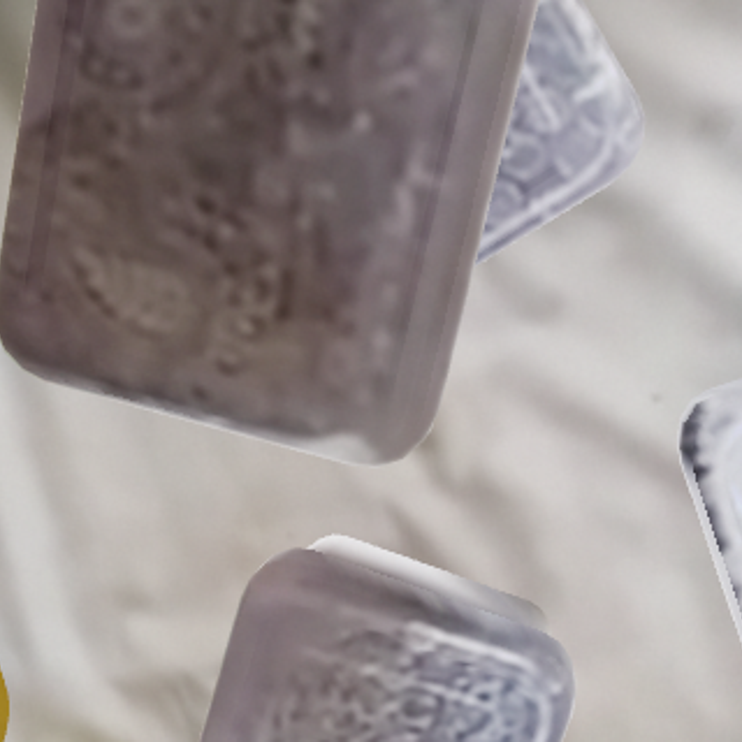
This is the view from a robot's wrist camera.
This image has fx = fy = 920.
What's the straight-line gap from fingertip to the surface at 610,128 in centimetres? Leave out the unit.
14.6
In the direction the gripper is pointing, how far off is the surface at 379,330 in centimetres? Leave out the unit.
8.9
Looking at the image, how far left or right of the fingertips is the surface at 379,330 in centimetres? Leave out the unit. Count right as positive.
-1.9
